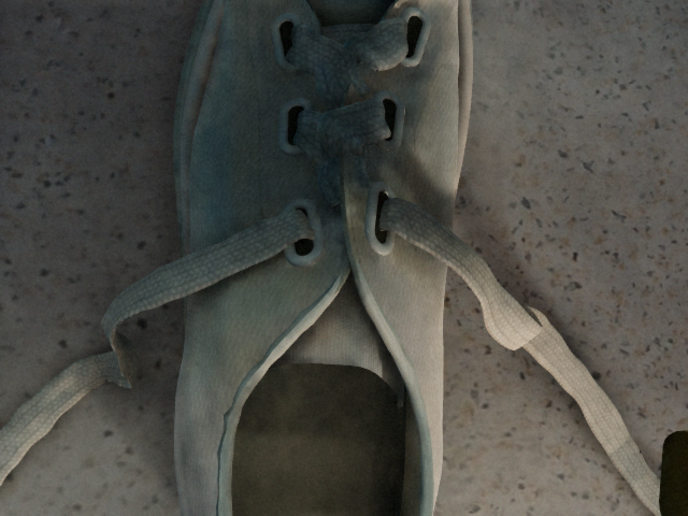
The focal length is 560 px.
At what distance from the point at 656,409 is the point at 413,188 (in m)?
0.153

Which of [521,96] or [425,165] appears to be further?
[521,96]

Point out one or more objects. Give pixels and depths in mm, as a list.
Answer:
- shoelace [410, 218]: 139 mm

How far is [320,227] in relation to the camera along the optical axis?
0.136 metres

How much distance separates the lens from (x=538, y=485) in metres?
0.217

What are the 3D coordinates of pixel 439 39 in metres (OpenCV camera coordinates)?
(0.029, -0.067, 0.170)

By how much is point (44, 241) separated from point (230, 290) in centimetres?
10.4

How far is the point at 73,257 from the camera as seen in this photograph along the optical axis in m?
0.202

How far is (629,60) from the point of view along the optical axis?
23.6cm

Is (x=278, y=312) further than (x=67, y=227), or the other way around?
(x=67, y=227)

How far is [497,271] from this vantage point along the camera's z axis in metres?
0.222

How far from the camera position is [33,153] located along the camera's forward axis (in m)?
0.203

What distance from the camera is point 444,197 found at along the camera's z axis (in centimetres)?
16.3

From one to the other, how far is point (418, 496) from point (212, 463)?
6.8 cm

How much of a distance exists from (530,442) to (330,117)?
0.502 feet

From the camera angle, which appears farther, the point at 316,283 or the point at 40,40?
the point at 40,40

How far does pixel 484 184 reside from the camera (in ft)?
0.734

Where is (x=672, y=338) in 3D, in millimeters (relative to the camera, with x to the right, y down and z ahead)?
(135, 33, 229)
